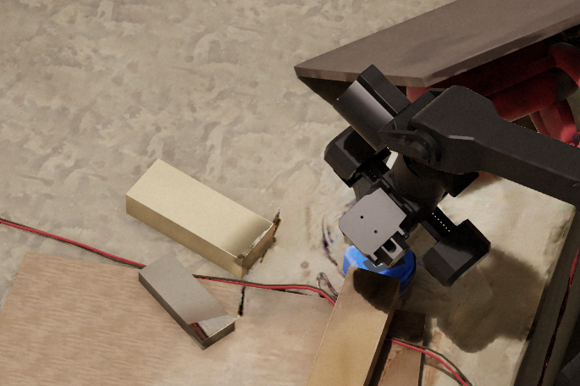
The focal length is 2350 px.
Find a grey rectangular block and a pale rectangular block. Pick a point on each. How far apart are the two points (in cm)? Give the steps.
Grey rectangular block: pixel (208, 321), depth ≈ 239.6 cm
Pale rectangular block: pixel (237, 245), depth ≈ 245.6 cm
Gap across the image ≈ 8.4 cm
Depth gap = 245.6 - 239.6 = 6.0 cm
Straight-line distance = sqrt(gap across the image^2 + depth gap^2) = sqrt(8.4^2 + 6.0^2) = 10.3 cm
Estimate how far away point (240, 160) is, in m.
2.563
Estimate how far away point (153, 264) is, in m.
2.431
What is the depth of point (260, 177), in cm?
255.1
